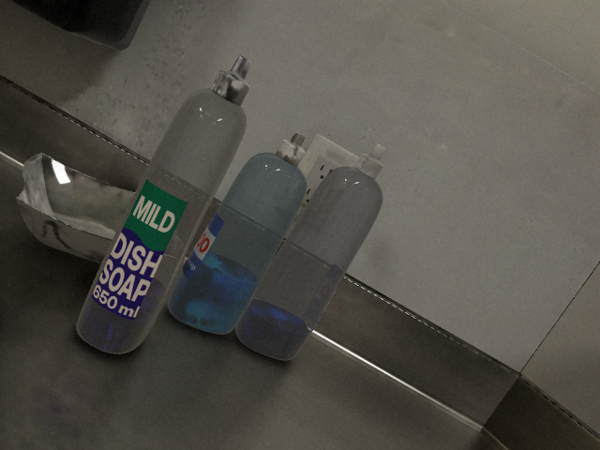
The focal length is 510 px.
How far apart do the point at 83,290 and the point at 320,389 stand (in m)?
0.28

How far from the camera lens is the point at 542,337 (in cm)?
69.8

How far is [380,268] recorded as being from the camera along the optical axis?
2.295ft

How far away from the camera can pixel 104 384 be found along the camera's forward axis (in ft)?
1.30

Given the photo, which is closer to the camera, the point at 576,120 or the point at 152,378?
the point at 152,378

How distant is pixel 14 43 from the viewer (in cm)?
68.7

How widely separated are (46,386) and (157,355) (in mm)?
118

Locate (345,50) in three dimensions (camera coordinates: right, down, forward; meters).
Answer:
(0.058, -0.225, 0.654)

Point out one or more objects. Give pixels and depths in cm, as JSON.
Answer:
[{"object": "clear soap bottle", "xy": [165, 201], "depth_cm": 40.0}, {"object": "blue dish soap bottle", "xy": [225, 272], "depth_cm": 53.3}]

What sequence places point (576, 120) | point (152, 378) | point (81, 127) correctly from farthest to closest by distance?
point (81, 127), point (576, 120), point (152, 378)

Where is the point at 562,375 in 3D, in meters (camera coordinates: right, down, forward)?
(0.348, 0.200, 0.675)

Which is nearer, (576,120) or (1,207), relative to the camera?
(1,207)

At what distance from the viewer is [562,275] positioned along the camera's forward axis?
0.68m

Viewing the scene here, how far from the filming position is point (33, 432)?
0.32 m

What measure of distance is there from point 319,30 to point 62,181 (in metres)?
0.38

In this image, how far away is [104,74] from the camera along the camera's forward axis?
2.245ft

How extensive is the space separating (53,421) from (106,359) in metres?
0.09

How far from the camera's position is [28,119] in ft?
2.28
